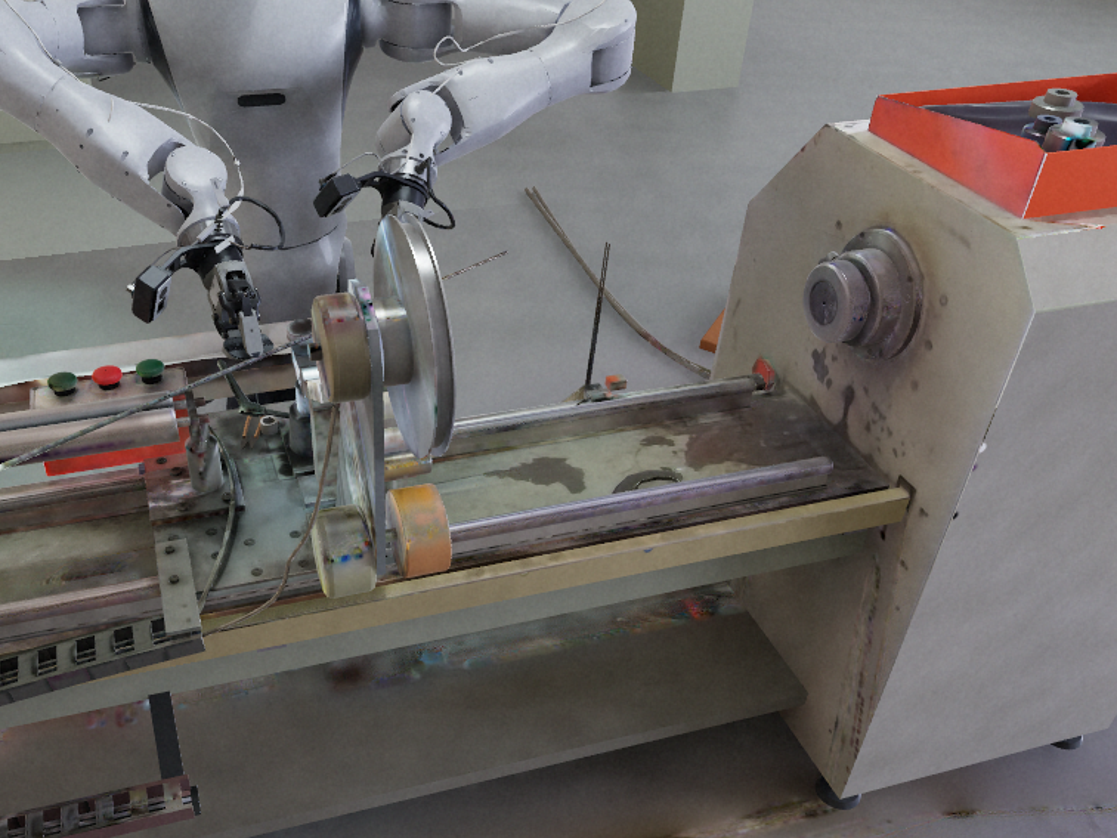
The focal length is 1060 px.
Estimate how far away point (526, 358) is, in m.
3.250
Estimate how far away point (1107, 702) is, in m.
2.005
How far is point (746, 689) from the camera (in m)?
1.984
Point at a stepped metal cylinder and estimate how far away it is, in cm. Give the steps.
Location: (835, 322)
Edges: (835, 260), (835, 342)
Size in the image = 342 - 260 = 82 px
Real size ~ 11.9 cm
Depth = focal length * real size / size in the image = 1060 * 11.9 / 82 = 153.8 cm
